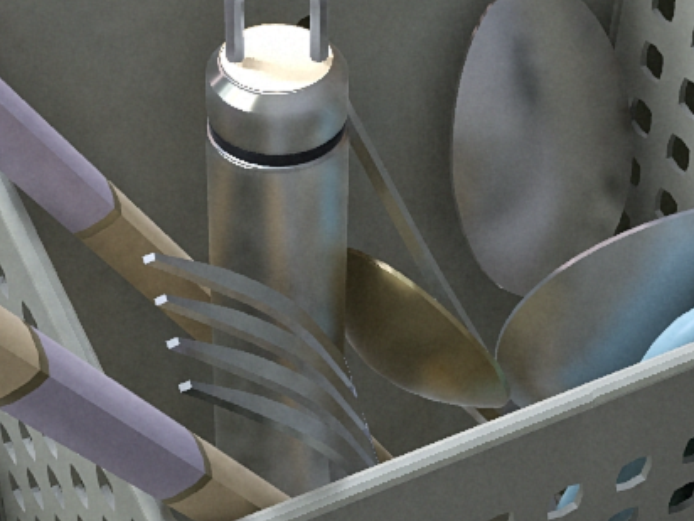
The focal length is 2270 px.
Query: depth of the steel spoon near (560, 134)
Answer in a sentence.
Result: The steel spoon near (560, 134) lies at roughly 13.1 in from the camera.
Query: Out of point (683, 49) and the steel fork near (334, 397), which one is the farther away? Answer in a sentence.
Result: Ranking point (683, 49) and the steel fork near (334, 397) by depth, the farther comes out as point (683, 49).
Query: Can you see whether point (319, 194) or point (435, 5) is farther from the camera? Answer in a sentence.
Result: In terms of distance to the camera, between point (319, 194) and point (435, 5) the larger belongs to point (435, 5).
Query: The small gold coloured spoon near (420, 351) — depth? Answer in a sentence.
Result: From the viewpoint of this photo, the small gold coloured spoon near (420, 351) is 11.6 in away.
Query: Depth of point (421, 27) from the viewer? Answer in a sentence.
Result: Relative to the camera, point (421, 27) sits at a depth of 12.9 in.
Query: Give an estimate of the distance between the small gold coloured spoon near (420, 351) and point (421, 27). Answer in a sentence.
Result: The segment joining the small gold coloured spoon near (420, 351) and point (421, 27) has a length of 2.2 in.
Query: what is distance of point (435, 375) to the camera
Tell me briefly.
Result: Measured from the camera, point (435, 375) is 11.7 in away.
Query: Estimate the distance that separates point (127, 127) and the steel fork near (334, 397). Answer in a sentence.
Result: The actual distance between point (127, 127) and the steel fork near (334, 397) is close to 2.2 in.
